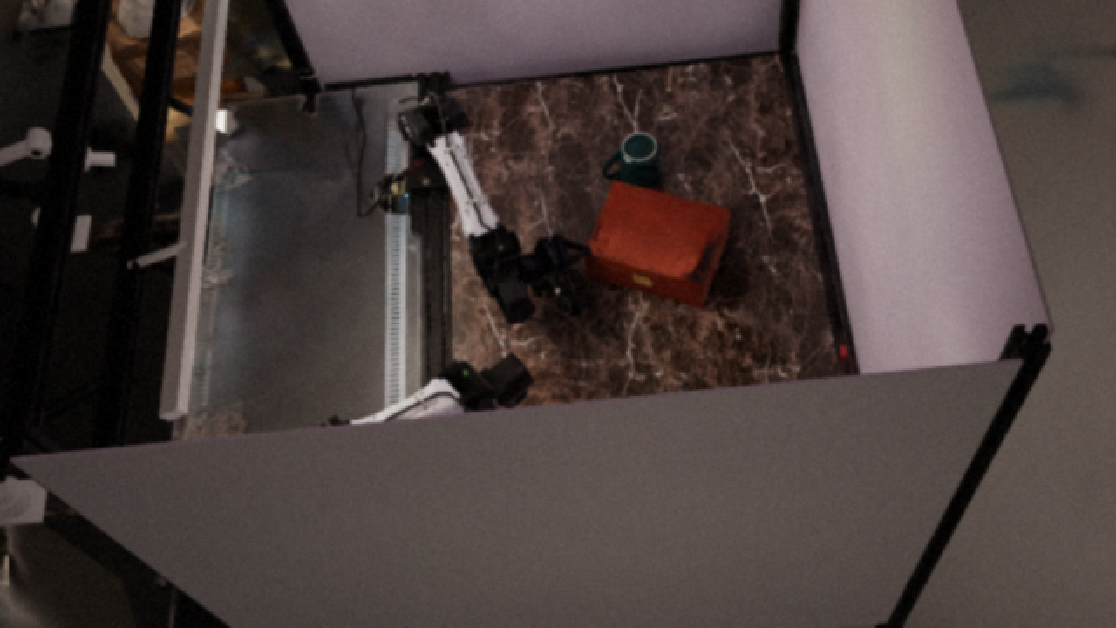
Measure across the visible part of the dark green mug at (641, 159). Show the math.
True span ≈ 9.5 cm
Edges: (615, 154), (662, 163)
Apparent span = sqrt((662 - 615)^2 + (163 - 154)^2) = 48 px
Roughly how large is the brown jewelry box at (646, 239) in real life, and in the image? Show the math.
True span ≈ 23.9 cm
Edges: (594, 225), (718, 259)
Apparent span = sqrt((718 - 594)^2 + (259 - 225)^2) = 129 px
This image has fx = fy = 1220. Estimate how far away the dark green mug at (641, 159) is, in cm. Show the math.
Depth = focal length * true span / apparent span = 1220 * 9.5 / 48 = 241.5 cm
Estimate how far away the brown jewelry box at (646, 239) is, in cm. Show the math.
Depth = focal length * true span / apparent span = 1220 * 23.9 / 129 = 226.0 cm
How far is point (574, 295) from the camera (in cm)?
219.6
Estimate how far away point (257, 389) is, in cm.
228.9
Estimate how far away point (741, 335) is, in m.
2.244
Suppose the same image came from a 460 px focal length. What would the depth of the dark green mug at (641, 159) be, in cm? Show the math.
Depth = focal length * true span / apparent span = 460 * 9.5 / 48 = 91.0 cm
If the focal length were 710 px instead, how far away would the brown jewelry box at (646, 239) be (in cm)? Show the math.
Depth = focal length * true span / apparent span = 710 * 23.9 / 129 = 131.5 cm
